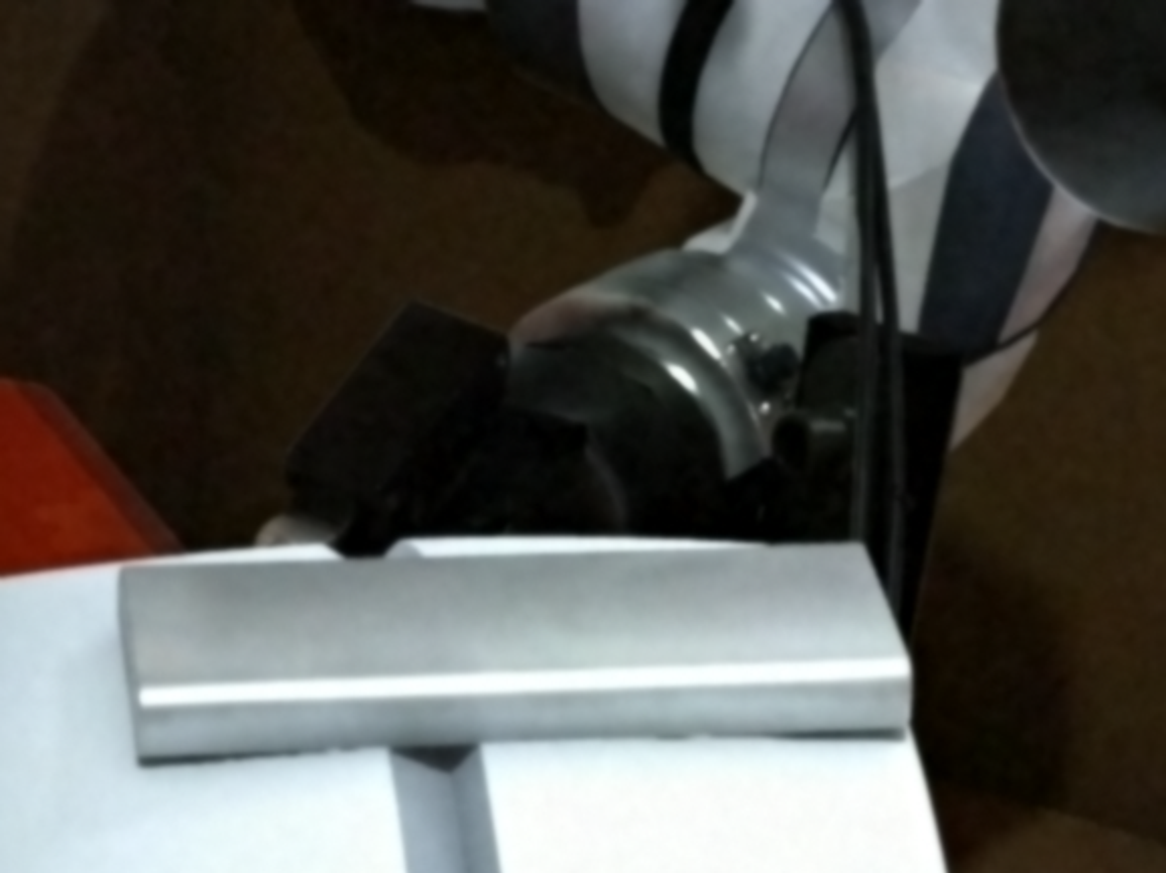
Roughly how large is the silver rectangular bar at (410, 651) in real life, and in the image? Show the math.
True size ≈ 9.0 cm
Endpoints: (123, 661), (899, 636)
Size in the image = √((899 − 123)² + (661 − 636)²) = 776 px
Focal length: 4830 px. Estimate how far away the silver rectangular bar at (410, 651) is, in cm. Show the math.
Depth = focal length × true size ÷ size in the image = 4830 × 9.0 ÷ 776 = 56.0 cm
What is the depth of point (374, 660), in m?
0.550
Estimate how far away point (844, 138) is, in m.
1.297
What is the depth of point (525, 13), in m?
1.275
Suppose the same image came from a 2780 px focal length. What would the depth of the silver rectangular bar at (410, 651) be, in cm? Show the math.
Depth = focal length × true size ÷ size in the image = 2780 × 9.0 ÷ 776 = 32.2 cm
